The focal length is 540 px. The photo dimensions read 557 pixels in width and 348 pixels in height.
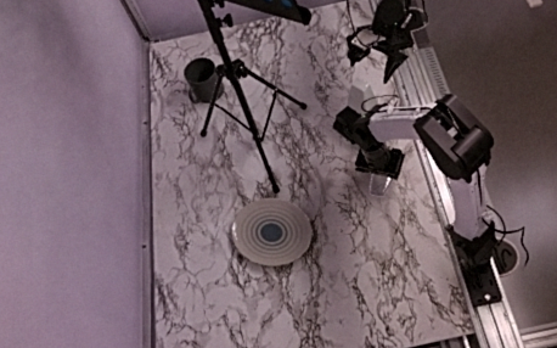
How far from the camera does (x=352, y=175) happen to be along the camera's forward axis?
1394mm

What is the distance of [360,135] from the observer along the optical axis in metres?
1.12

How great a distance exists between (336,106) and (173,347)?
2.494ft

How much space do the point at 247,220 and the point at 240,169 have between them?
0.16 meters

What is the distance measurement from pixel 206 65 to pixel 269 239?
1.908 ft

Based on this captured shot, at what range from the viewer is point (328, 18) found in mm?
1721

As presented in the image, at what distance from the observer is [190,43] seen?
177.7 centimetres

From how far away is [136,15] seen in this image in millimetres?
1773

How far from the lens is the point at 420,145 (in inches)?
55.31

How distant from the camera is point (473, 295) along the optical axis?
115.0 centimetres

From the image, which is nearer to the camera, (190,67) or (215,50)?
(190,67)

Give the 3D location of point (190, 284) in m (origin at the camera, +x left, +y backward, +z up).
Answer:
(0.209, -1.321, -0.265)

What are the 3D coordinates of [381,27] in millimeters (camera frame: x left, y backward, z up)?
(-232, -1230, 328)

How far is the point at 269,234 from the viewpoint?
1.34 metres

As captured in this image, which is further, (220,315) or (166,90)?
(166,90)

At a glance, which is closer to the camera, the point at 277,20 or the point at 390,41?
the point at 390,41

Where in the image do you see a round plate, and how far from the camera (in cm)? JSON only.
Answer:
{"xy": [265, 229], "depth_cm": 135.3}

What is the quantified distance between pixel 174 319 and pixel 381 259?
50.1 centimetres
